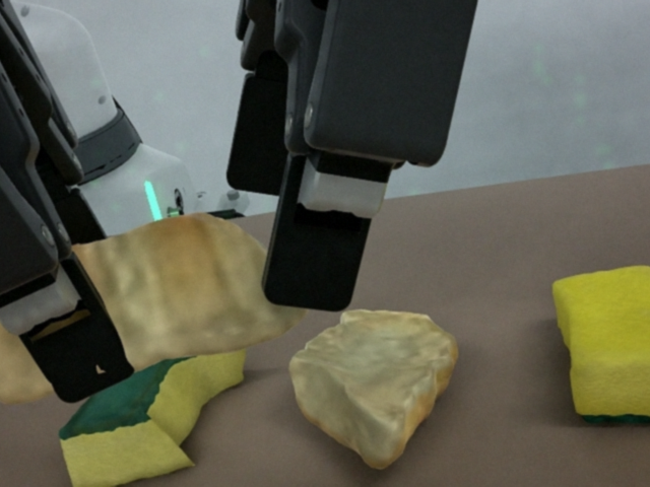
Between the point at (x=484, y=290) and the point at (x=262, y=205), the one closer to the camera is the point at (x=484, y=290).
From where the picture was taken, the cream food chunk at (x=387, y=354) is about 34 cm away.
The Euclidean distance from the point at (x=484, y=290) to the cream food chunk at (x=387, y=354) measures 9 cm.
The camera's distance to the point at (x=405, y=143) comes out to 18 cm.
The camera's distance to the point at (x=23, y=285) comes out to 21 cm.
The depth gap between the point at (x=346, y=246) and the farther point at (x=581, y=345) is 9 cm.
The estimated distance from the point at (x=106, y=438) to the point at (x=405, y=143) is 22 cm.
